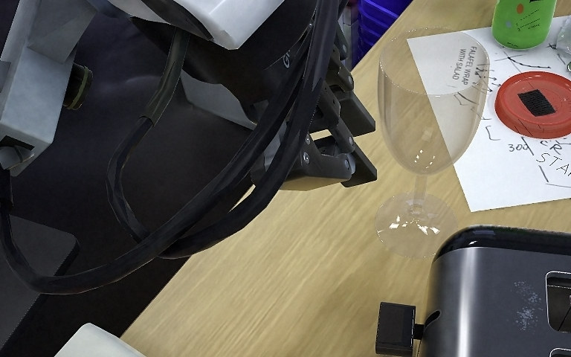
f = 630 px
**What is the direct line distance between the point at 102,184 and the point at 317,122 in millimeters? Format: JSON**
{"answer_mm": 1478}

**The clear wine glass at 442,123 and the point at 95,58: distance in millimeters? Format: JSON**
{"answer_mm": 1816}

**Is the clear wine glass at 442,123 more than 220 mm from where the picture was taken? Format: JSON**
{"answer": true}

